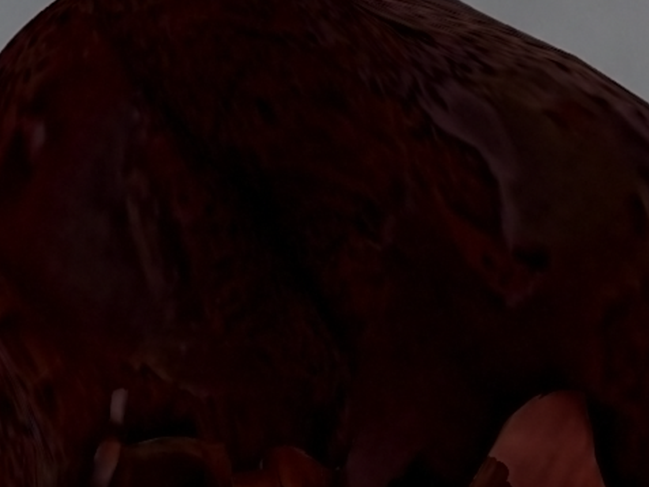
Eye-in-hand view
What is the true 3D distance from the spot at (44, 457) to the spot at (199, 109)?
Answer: Approximately 57 millimetres.
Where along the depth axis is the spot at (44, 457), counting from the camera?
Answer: Approximately 83 millimetres.
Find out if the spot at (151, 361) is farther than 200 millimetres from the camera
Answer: No.
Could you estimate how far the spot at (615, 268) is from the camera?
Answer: Approximately 66 millimetres.
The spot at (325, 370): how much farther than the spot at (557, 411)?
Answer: Approximately 31 millimetres.
